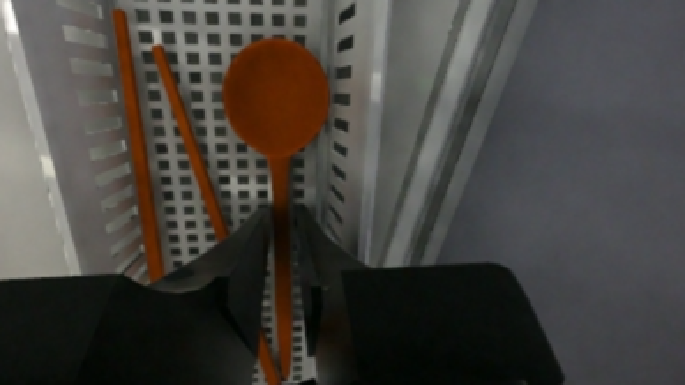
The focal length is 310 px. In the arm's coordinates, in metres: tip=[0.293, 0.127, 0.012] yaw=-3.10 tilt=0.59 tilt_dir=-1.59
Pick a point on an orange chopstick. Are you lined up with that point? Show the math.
Orange chopstick: pixel (163, 69)
Spot straight below the gripper: (279, 194)
Error right in the picture ≈ -0.042 m
Error up in the picture ≈ 0.055 m
Picture right, in the arm's axes = (cos(yaw), sin(yaw)) = (cos(-3.10), sin(-3.10)) = (-0.999, -0.042)
Picture up, in the arm's axes = (-sin(yaw), cos(yaw)) = (0.042, -0.999)
Move = error right · picture right + error up · picture up = -0.042 · (-0.999, -0.042) + 0.055 · (0.042, -0.999) = (0.044, -0.053) m
Target = tip + move = (0.293, 0.127) + (0.044, -0.053) = (0.337, 0.074) m
Length of the move = √(0.044² + (-0.053)²) = 0.069 m
Lined up (within 0.02 m)? 0.069 ≥ 0.02, so no
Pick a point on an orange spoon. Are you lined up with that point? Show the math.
Orange spoon: pixel (286, 105)
Spot straight below the gripper: (279, 194)
Error right in the picture ≈ 0.005 m
Error up in the picture ≈ 0.039 m
Picture right, in the arm's axes = (cos(yaw), sin(yaw)) = (cos(-3.10), sin(-3.10)) = (-0.999, -0.042)
Picture up, in the arm's axes = (-sin(yaw), cos(yaw)) = (0.042, -0.999)
Move = error right · picture right + error up · picture up = 0.005 · (-0.999, -0.042) + 0.039 · (0.042, -0.999) = (-0.003, -0.039) m
Target = tip + move = (0.293, 0.127) + (-0.003, -0.039) = (0.290, 0.088) m
Length of the move = √((-0.003)² + (-0.039)²) = 0.039 m
Lined up (within 0.02 m)? 0.039 ≥ 0.02, so no
